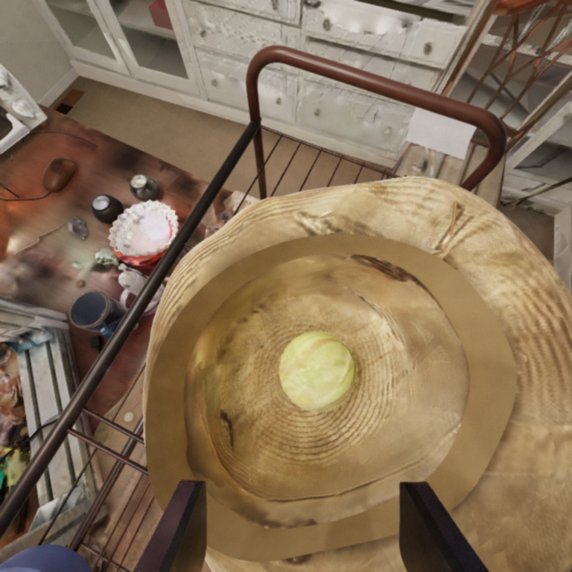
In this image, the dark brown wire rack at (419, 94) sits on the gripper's right.
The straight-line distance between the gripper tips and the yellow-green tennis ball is 11 cm.
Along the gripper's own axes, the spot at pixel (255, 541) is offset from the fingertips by 2 cm left, 8 cm down and 6 cm forward.
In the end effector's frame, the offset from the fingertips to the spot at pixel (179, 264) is 9 cm left, 7 cm up and 13 cm forward.
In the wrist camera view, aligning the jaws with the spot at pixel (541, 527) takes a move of 11 cm right and 5 cm down.
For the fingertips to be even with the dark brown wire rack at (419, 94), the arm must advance 18 cm.
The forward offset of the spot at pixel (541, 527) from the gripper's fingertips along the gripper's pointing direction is 4 cm.
